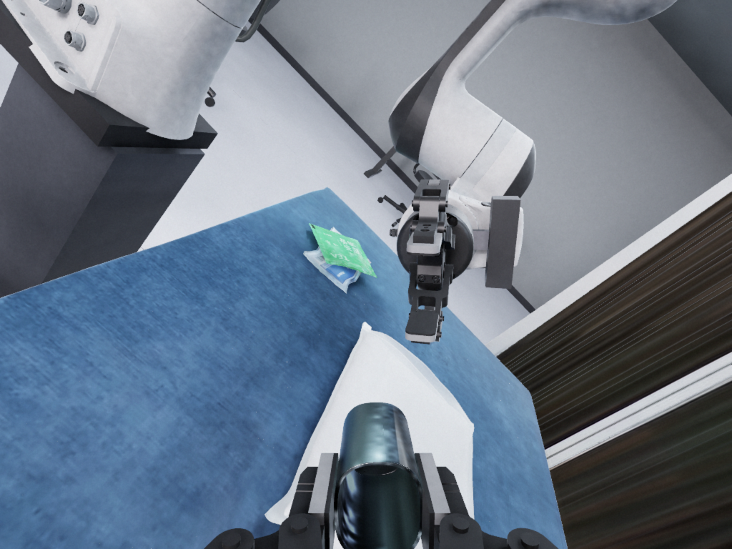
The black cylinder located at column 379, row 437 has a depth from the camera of 15.6 centimetres.
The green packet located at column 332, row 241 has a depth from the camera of 59.6 centimetres.
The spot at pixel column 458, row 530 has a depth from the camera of 11.7 centimetres.
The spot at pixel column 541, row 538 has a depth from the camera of 11.5 centimetres.
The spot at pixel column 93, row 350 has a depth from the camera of 26.3 centimetres.
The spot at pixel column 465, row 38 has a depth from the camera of 42.6 centimetres.
